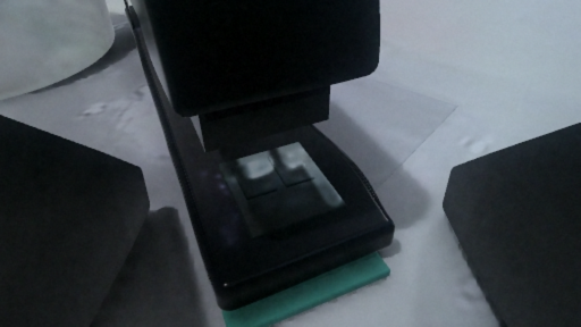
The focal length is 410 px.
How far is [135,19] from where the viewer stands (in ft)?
0.578

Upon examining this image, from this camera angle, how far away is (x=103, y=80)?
0.506ft

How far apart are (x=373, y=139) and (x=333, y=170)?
31 mm

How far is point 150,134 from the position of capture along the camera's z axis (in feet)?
0.414

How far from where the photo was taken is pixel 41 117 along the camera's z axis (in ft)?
0.443

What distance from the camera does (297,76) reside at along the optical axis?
0.203 feet

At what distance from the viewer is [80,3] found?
0.153 metres

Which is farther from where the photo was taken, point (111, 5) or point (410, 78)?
point (111, 5)

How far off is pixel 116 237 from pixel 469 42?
0.527ft

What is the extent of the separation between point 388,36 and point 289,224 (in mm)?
127

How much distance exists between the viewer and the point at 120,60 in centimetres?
16.7

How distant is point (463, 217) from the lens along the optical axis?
0.282 ft

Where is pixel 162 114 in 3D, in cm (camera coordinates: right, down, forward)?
(-3.7, -1.4, 11.9)

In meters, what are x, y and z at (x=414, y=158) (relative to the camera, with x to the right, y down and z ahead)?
(0.035, -0.001, 0.115)

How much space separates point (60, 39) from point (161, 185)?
8.2 centimetres

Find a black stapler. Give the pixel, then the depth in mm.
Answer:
(243, 116), 69 mm

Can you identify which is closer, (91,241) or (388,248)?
(91,241)
